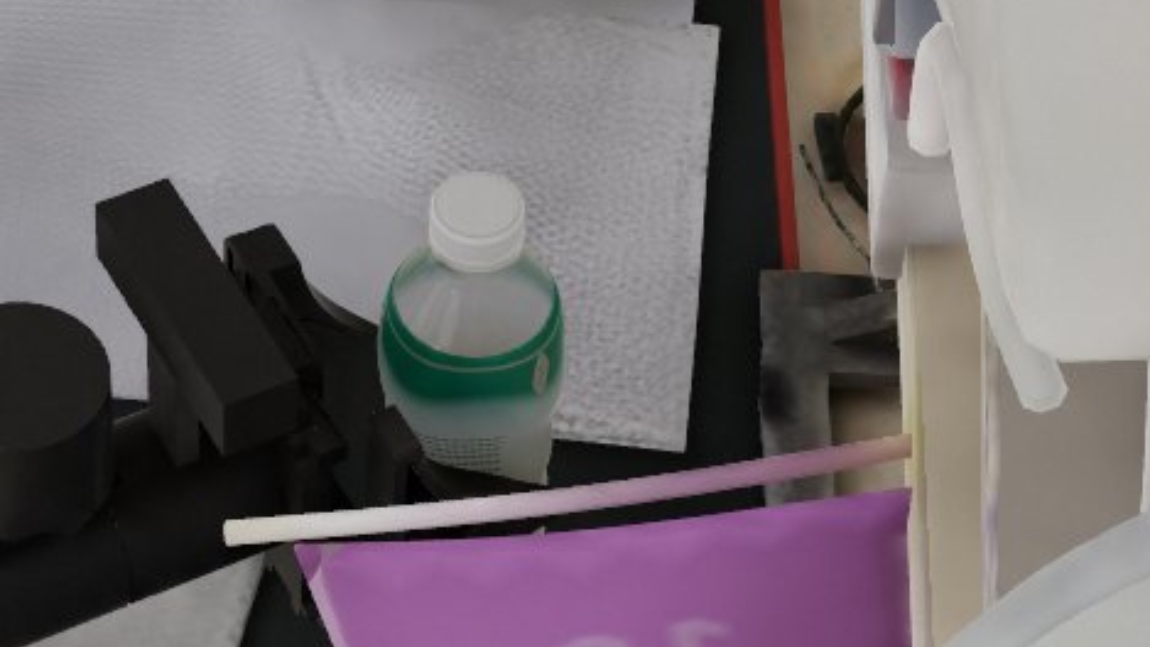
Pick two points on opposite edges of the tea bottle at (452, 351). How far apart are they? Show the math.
True size ≈ 6.2 cm
Edges: (378, 338), (565, 371)
Size in pixels = √((565 - 378)² + (371 - 338)²) = 190 px
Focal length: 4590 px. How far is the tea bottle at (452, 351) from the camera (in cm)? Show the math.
Depth = focal length × true size / size in pixels = 4590 × 6.2 / 190 = 149.8 cm
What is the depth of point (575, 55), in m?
1.797
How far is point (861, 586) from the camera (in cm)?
106.6
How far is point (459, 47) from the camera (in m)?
1.795
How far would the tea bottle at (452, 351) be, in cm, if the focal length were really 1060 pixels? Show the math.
Depth = focal length × true size / size in pixels = 1060 × 6.2 / 190 = 34.6 cm
